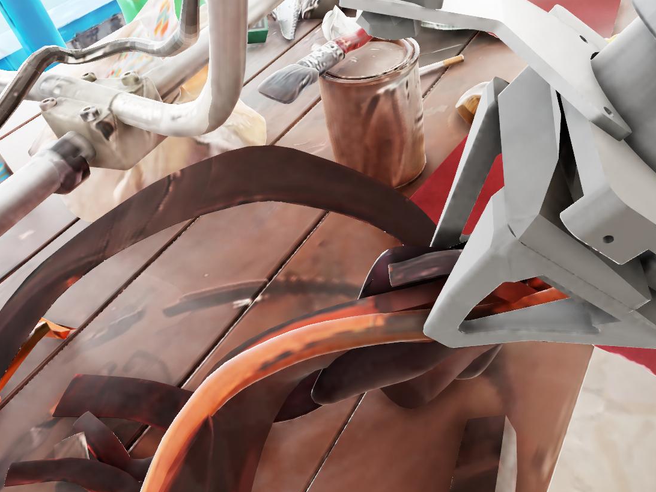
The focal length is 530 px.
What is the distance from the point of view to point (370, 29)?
13.6 centimetres

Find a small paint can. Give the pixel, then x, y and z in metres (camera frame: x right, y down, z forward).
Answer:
[361,140], at (0.026, -0.081, 0.404)

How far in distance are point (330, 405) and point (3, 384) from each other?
20.9cm

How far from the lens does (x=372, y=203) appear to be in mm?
326

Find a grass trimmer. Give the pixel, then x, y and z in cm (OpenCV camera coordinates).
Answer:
(123,122), at (-13.9, -8.4, 36.0)

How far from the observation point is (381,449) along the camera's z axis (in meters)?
0.294

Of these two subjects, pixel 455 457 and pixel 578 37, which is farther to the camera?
pixel 455 457

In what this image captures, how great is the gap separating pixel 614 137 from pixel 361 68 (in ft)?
0.939

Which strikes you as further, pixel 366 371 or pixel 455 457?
pixel 455 457

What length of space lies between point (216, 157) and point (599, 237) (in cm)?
25.6

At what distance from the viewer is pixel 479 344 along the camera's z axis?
0.197 m

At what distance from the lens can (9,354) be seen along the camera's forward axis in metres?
0.290

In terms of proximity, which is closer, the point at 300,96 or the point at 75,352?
the point at 75,352

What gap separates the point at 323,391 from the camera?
273 mm

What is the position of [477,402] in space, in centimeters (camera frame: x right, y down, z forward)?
(8.6, 8.9, 30.2)

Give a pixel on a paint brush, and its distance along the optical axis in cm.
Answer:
(321,60), 37.7 cm

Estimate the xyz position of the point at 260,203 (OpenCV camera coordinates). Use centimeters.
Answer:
(-5.9, -3.8, 46.3)

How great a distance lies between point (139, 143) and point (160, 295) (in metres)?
0.115

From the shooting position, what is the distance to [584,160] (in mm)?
120

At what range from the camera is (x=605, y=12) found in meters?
0.583
